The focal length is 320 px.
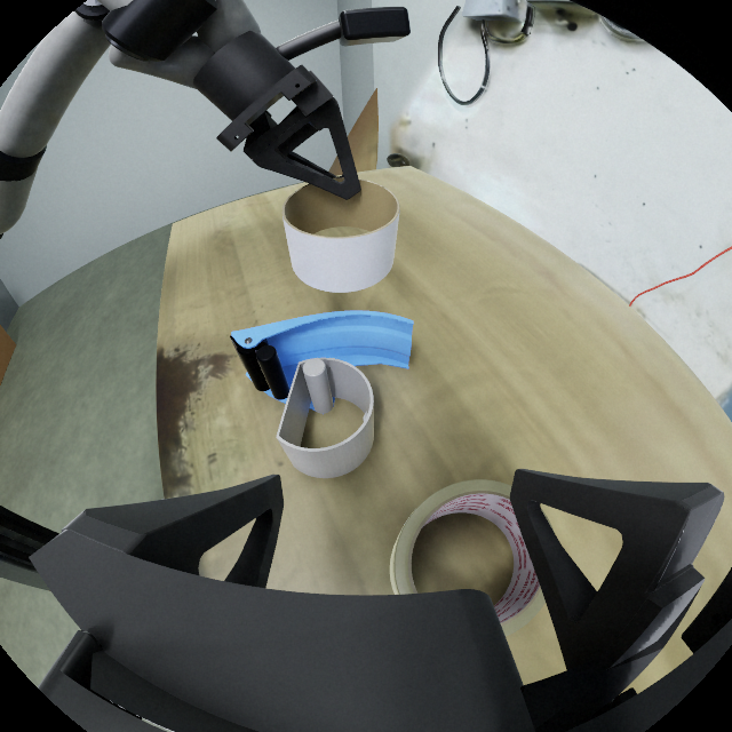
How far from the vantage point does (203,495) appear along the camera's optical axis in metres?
0.07

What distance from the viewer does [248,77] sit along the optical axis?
0.401ft

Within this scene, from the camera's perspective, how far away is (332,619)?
0.03 m

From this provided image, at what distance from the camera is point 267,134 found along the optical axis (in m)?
0.15

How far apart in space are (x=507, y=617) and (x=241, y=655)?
164mm

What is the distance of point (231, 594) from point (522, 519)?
0.344ft

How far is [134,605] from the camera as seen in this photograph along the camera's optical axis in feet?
0.08

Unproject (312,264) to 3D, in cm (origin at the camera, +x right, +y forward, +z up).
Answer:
(-3.5, 19.8, 6.6)

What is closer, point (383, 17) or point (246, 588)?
point (246, 588)

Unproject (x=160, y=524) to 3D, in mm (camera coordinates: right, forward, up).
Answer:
(-35, 42, -27)

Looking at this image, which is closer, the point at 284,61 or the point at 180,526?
the point at 180,526

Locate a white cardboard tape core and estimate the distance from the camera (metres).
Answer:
(357,262), 0.194 metres

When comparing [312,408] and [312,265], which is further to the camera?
[312,408]

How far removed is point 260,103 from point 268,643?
0.669ft

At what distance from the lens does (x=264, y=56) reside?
0.387 ft

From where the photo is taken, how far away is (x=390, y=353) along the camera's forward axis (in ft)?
0.91

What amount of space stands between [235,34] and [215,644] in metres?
0.25

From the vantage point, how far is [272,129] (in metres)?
0.15
